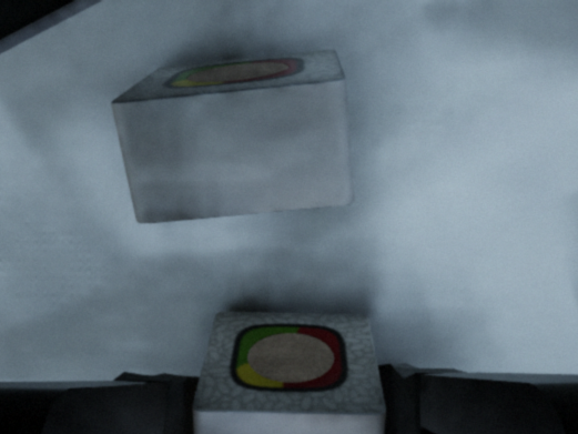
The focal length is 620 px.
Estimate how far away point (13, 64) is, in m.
0.130
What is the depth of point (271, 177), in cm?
10.0
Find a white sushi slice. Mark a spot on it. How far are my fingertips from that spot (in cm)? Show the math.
Where the fingertips would meet: pixel (290, 385), depth: about 14.2 cm
White sushi slice: pixel (267, 119), depth: about 9.7 cm
Forward = object depth - fingertip depth = 9.7 - 14.2 = -4.5 cm
Right of the fingertips: about -0.3 cm
Down from the fingertips: about -5.3 cm
Distance = sqrt(forward^2 + right^2 + down^2) = sqrt((-4.5)^2 + (-0.3)^2 + (-5.3)^2) = 7.0 cm
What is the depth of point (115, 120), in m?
0.097
